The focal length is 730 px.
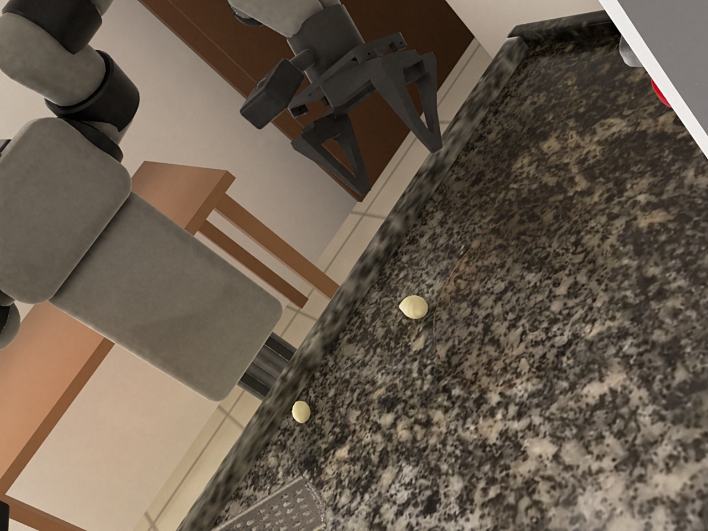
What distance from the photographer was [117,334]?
2.987 ft

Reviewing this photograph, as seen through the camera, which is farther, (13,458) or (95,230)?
(13,458)

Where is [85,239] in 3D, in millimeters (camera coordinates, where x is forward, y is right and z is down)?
(846, -313, -30)

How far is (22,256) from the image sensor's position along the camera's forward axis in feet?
2.659

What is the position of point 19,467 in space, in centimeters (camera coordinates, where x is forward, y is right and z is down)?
(162.2, -74.6, 45.0)

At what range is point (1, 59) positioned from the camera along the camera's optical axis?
0.772 m

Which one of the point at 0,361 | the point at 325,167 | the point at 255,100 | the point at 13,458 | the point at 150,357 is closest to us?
the point at 255,100

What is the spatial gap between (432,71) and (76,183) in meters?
0.451

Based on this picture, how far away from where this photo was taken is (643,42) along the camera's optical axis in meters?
0.196

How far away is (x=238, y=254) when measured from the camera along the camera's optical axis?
2.528 meters

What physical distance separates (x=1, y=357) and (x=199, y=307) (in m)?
1.523

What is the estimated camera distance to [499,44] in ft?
7.839

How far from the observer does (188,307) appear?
950mm

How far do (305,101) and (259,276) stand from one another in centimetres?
197.7

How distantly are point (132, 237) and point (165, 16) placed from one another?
66.52 inches

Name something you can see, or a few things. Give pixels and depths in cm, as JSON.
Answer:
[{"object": "silver metal hand grater", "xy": [274, 500], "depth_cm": 59.2}, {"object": "garlic clove", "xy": [415, 311], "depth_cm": 73.3}]

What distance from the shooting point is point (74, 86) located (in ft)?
2.698

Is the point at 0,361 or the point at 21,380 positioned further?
the point at 0,361
